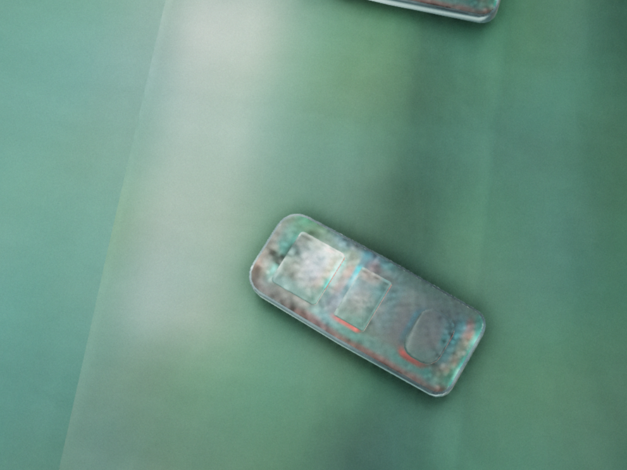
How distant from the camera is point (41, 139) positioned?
58.9 cm

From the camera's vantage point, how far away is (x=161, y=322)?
0.539m

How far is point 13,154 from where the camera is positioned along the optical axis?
0.588 metres

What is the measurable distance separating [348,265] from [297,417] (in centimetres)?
7.8

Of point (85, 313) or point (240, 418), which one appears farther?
point (85, 313)

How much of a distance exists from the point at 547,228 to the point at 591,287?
37 millimetres

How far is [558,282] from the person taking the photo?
524 millimetres

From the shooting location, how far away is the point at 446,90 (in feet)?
1.841

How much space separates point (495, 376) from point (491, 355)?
11mm

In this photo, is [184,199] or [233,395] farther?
[184,199]

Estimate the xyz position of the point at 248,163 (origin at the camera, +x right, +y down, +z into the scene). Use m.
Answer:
(-0.034, -0.038, 0.560)

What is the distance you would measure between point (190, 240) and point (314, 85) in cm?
10.6

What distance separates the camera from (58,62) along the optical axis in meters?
0.603

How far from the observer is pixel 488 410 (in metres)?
0.509

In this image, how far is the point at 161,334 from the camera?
537mm

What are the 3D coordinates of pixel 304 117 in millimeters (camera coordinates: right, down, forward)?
(-5, -62, 565)

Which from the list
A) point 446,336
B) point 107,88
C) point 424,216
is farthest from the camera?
point 107,88

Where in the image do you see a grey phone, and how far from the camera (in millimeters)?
[316, 264], 526 millimeters
